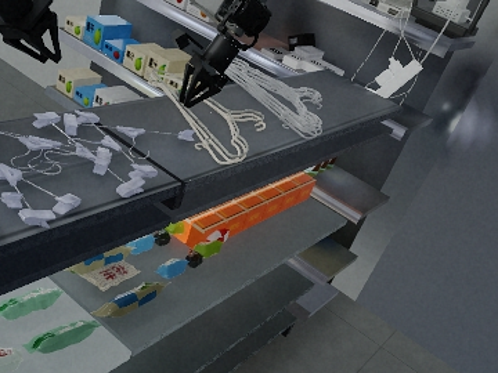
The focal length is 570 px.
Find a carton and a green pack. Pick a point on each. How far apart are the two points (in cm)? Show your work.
Carton: pixel (97, 26), depth ~ 287.3 cm
Green pack: pixel (44, 344), depth ~ 124.2 cm
Gap in the image plane ~ 133.1 cm
Depth gap = 287.3 - 124.2 = 163.1 cm
Straight-line distance = sqrt(gap in the image plane**2 + depth gap**2) = sqrt(133.1**2 + 163.1**2) = 210.5 cm
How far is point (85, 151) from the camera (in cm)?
105.4
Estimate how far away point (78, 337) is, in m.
1.305
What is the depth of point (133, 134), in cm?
117.1
